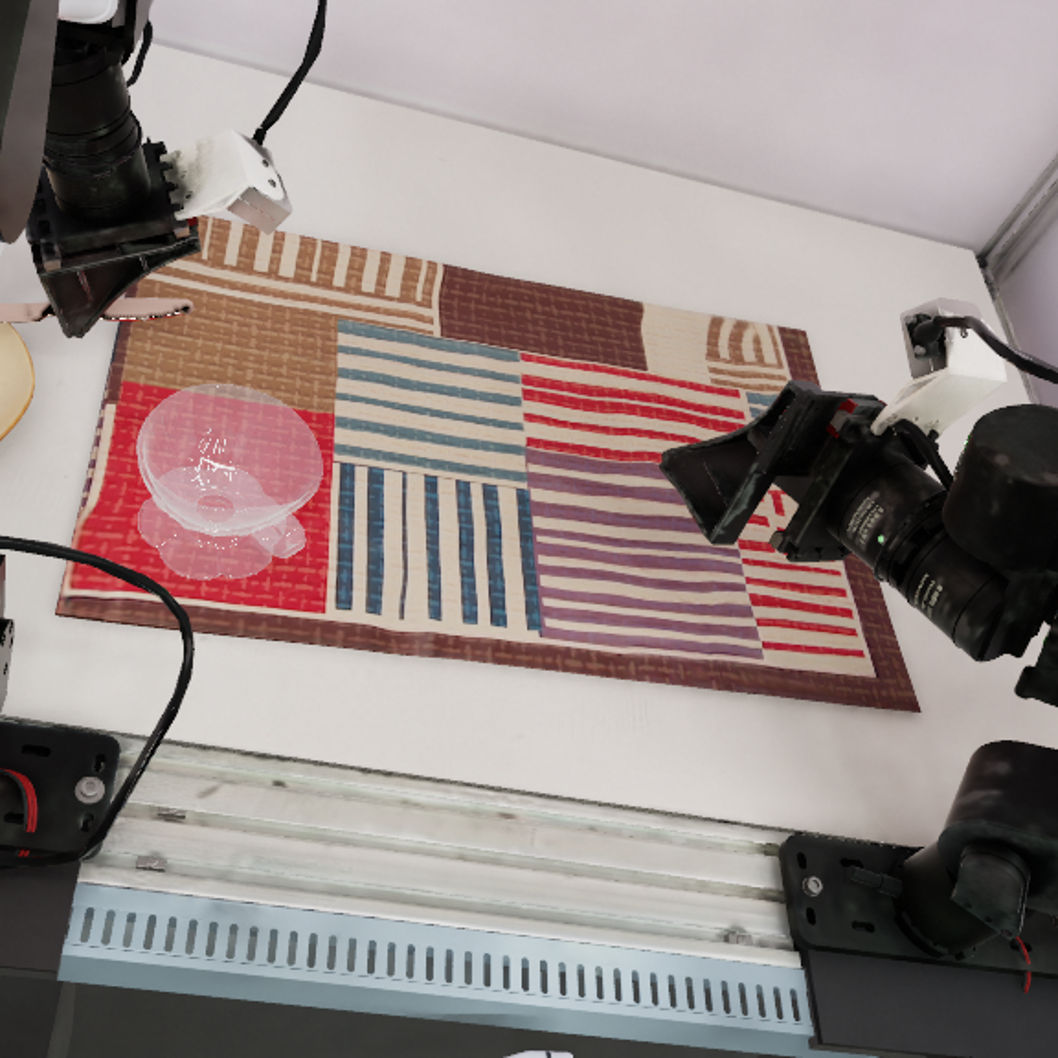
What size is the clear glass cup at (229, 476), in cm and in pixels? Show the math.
Real size ≈ 12.7 cm
Opposite edges: (228, 384), (232, 578)
Apparent size = √((232 - 228)² + (578 - 384)²) = 194 px
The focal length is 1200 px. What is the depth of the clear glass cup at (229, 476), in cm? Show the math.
Distance = focal length · real size / apparent size = 1200 · 12.7 / 194 = 78.6 cm
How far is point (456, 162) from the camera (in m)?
1.13
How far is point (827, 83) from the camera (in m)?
1.18
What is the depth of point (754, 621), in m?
0.88
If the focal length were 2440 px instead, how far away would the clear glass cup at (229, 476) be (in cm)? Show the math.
Distance = focal length · real size / apparent size = 2440 · 12.7 / 194 = 159.7 cm
